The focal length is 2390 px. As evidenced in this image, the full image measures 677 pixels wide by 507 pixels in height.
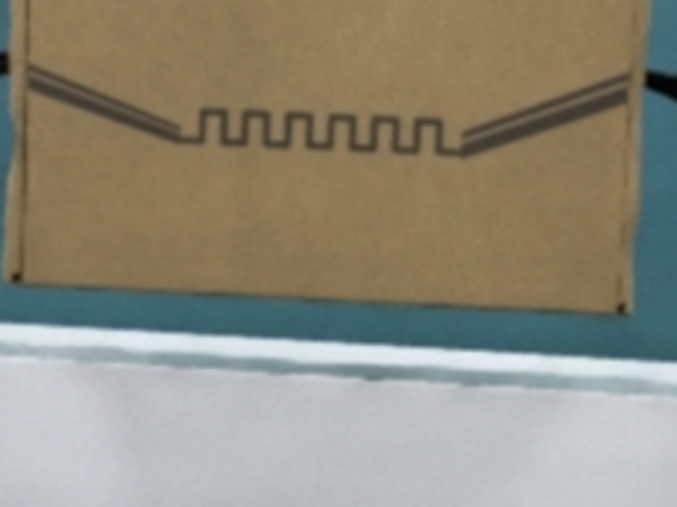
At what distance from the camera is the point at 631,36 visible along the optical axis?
792mm

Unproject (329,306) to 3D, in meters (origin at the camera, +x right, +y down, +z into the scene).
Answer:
(-0.004, 0.025, 1.125)

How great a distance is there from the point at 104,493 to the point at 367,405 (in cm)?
10.0

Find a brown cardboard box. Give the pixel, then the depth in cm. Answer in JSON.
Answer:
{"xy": [262, 95], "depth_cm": 80.5}

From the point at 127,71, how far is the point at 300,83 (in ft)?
0.193

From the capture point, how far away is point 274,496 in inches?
33.35

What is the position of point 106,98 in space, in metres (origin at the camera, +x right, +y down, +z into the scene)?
(-0.078, -0.053, 0.810)

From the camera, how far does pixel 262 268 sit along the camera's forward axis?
812 mm

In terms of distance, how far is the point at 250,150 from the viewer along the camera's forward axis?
31.80 inches

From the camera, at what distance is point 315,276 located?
811 millimetres

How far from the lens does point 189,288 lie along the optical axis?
0.815 metres

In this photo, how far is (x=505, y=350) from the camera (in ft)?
3.665

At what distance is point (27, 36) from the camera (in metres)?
0.813
